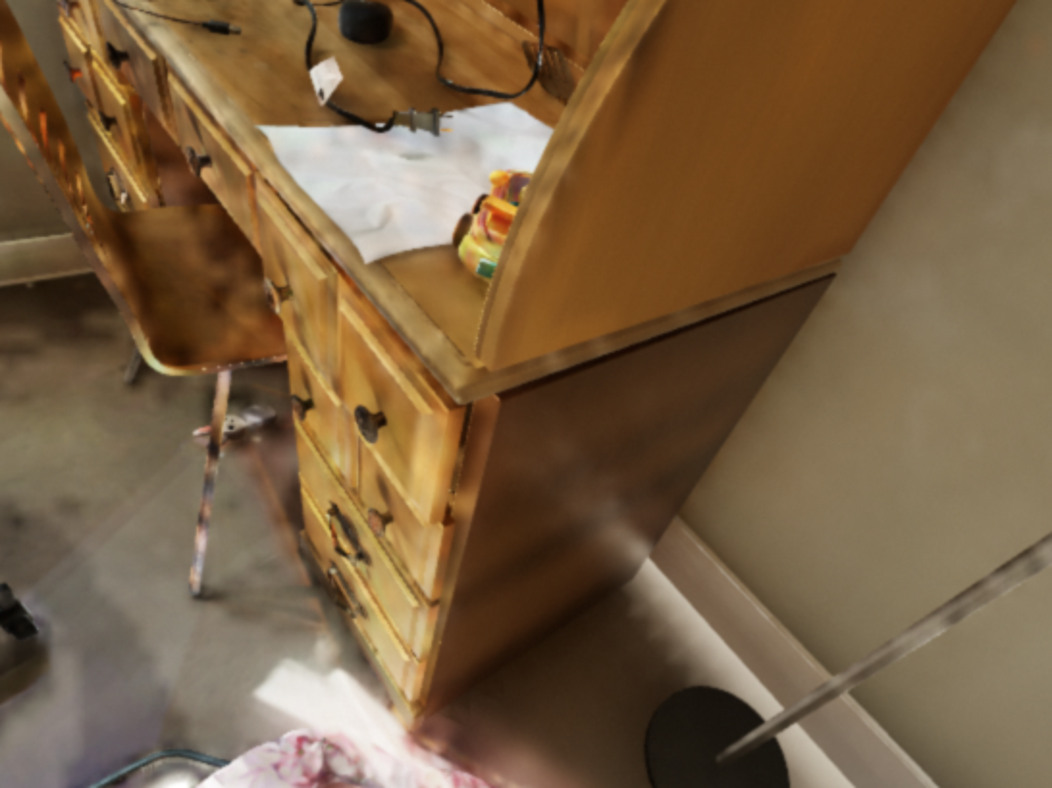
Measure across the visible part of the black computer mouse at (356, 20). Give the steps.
Physical size ~ 6.8 cm
Opposite edges: (337, 20), (393, 20)
Size in pixels = 393 - 337 = 56 px
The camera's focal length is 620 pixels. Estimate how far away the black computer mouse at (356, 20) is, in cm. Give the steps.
Depth = focal length * physical size / size in pixels = 620 * 6.8 / 56 = 75.3 cm
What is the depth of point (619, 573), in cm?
110.3
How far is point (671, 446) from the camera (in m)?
0.77
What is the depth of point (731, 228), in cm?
48.3
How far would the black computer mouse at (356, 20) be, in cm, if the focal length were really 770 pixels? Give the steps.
Depth = focal length * physical size / size in pixels = 770 * 6.8 / 56 = 93.5 cm
